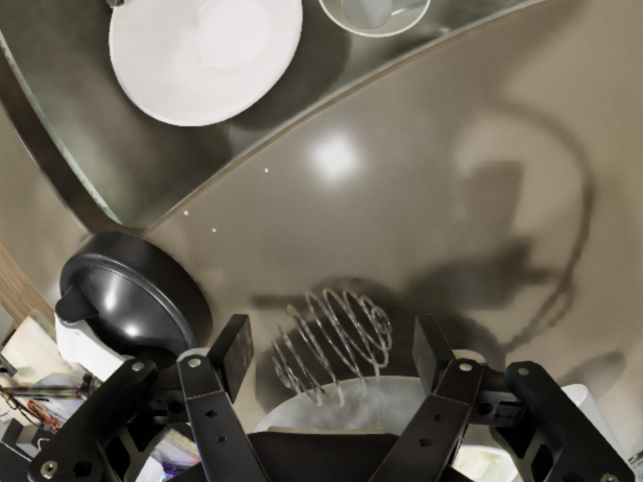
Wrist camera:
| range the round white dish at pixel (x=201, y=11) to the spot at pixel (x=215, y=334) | 279mm |
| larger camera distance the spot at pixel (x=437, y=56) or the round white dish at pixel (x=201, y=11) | The round white dish at pixel (x=201, y=11) |
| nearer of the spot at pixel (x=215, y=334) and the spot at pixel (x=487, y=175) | The spot at pixel (x=487, y=175) |
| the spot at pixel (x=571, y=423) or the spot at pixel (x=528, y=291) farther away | The spot at pixel (x=528, y=291) |
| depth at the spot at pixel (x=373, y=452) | 64mm |
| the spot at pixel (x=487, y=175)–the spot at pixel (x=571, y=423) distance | 98mm |
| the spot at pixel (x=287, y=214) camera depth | 138mm |
